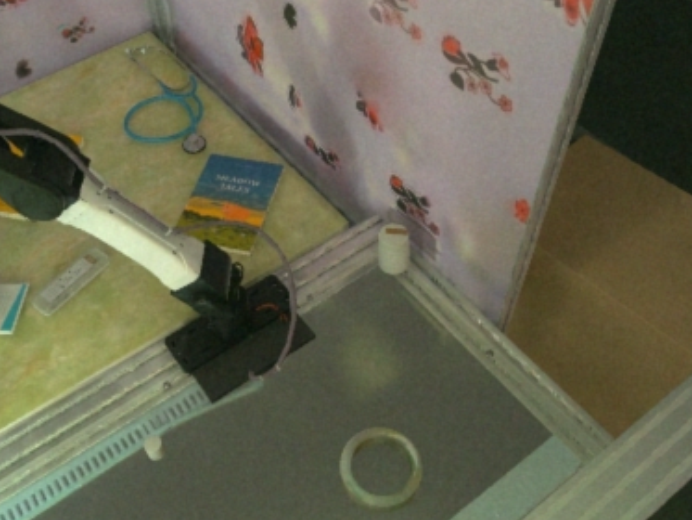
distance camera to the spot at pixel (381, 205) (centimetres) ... 120.8
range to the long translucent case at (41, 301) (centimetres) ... 109.0
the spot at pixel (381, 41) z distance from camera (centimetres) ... 97.2
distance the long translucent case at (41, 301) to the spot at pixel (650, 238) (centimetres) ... 98.0
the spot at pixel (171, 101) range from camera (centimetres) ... 140.8
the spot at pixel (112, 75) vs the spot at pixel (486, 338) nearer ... spot at pixel (486, 338)
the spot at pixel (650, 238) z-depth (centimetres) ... 120.8
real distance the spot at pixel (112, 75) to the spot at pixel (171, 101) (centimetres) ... 16.2
